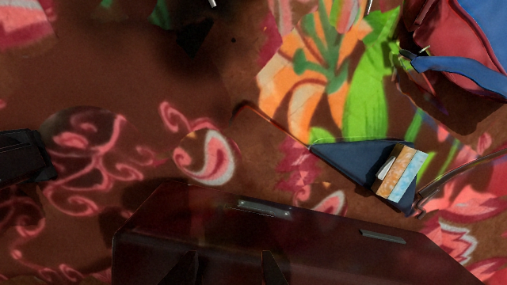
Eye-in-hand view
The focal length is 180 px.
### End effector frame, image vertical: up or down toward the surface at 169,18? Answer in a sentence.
For the jaws to point directly at the surface at 169,18, the camera frame direction is up.

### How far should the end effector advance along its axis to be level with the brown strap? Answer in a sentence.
Projected onto the approach axis, the distance from the fingertips to the brown strap comes to 141 mm.

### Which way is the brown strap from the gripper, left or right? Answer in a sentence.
To bring the tool in line with the brown strap, nudge it right.

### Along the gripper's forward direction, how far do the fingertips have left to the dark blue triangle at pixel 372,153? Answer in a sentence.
The fingertips would draw level with the dark blue triangle at pixel 372,153 after a forward move of 136 mm.

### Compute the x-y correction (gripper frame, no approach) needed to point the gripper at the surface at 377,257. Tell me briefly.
The gripper should go 143 mm right and 88 mm down.

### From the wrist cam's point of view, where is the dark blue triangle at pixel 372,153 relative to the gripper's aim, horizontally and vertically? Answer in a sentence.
Relative to where the gripper currently aims, the dark blue triangle at pixel 372,153 lies 158 mm right and 7 mm up.

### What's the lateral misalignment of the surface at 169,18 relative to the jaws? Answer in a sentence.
Measured left/right from the fingertips, the surface at 169,18 sits 73 mm left.

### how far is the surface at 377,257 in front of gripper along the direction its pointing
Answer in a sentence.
The gripper's remaining advance to be level with the surface at 377,257 is 76 mm.

